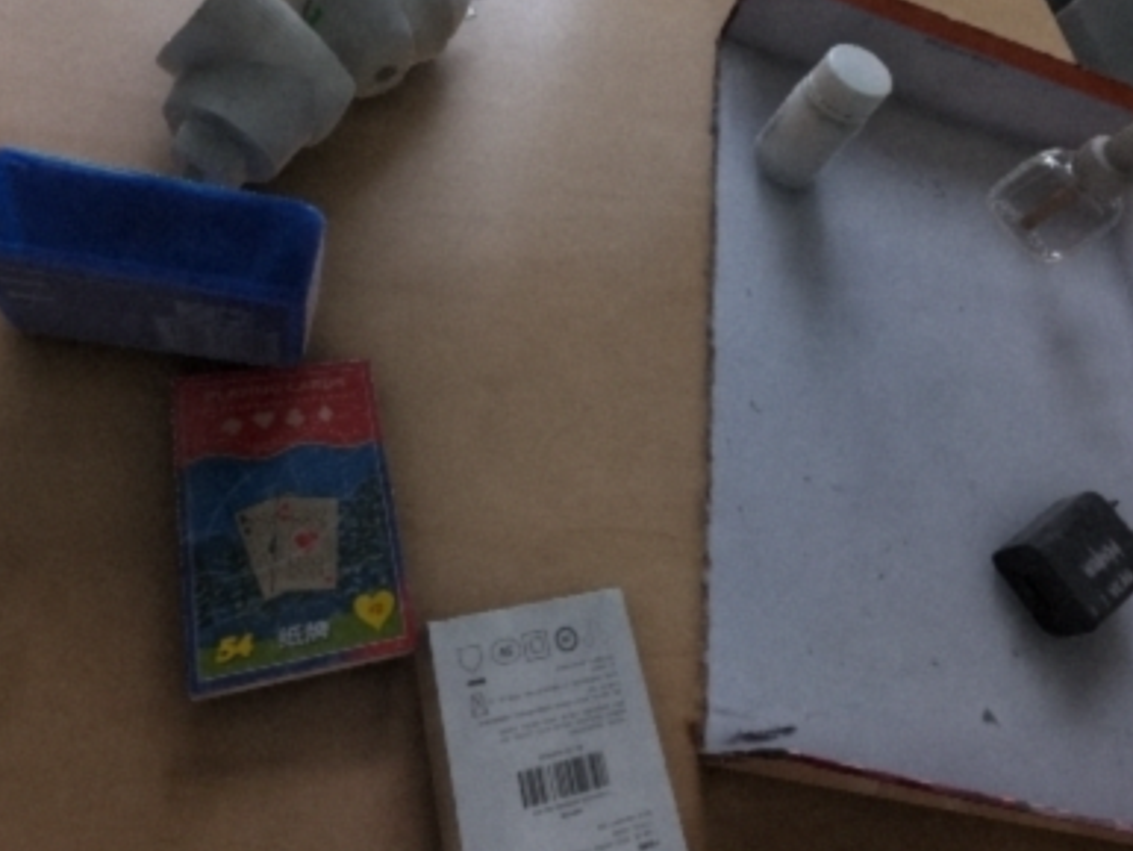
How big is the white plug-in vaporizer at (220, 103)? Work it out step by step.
Actual size ≈ 6.3 cm
Edge pixels: (170, 154), (302, 22)
Apparent size = √((302 - 170)² + (154 - 22)²) = 187 px
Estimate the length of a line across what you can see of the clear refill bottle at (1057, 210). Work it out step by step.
Actual size ≈ 4.8 cm
Edge pixels: (1015, 167), (1091, 244)
Apparent size = √((1091 - 1015)² + (244 - 167)²) = 108 px
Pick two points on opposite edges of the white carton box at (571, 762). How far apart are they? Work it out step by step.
Actual size ≈ 6.2 cm
Edge pixels: (432, 788), (658, 746)
Apparent size = √((658 - 432)² + (788 - 746)²) = 230 px
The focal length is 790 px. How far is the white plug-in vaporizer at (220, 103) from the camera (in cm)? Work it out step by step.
Depth = focal length · actual size / apparent size = 790 · 6.3 / 187 = 26.6 cm
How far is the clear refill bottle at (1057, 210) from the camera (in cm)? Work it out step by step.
Depth = focal length · actual size / apparent size = 790 · 4.8 / 108 = 35.1 cm
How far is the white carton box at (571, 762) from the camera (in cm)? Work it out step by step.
Depth = focal length · actual size / apparent size = 790 · 6.2 / 230 = 21.3 cm
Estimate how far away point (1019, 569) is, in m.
0.289
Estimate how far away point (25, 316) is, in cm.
23.6
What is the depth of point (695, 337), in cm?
31.5
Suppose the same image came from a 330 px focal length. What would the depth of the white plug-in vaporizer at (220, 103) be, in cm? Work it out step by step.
Depth = focal length · actual size / apparent size = 330 · 6.3 / 187 = 11.1 cm
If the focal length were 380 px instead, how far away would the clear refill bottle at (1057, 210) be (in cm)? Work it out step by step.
Depth = focal length · actual size / apparent size = 380 · 4.8 / 108 = 16.9 cm
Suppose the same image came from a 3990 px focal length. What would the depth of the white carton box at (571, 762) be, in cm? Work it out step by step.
Depth = focal length · actual size / apparent size = 3990 · 6.2 / 230 = 107.6 cm
